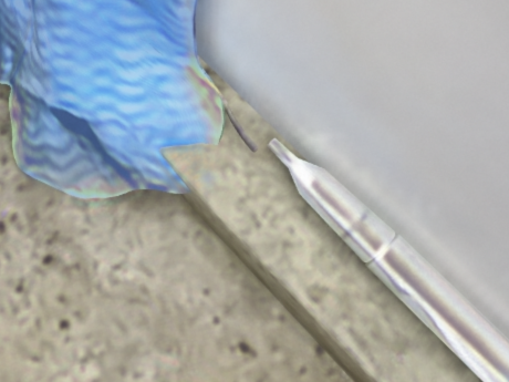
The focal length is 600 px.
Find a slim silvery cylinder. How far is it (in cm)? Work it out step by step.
Pixel: (501, 365)
Edges: (387, 286), (419, 253)
Apparent size = sqrt((419 - 387)^2 + (286 - 253)^2) = 46 px
Physical size ≈ 1.5 cm
Depth = focal length * physical size / apparent size = 600 * 1.5 / 46 = 19.6 cm
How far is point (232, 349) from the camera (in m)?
0.213
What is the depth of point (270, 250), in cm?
20.6
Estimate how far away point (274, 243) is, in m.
0.207
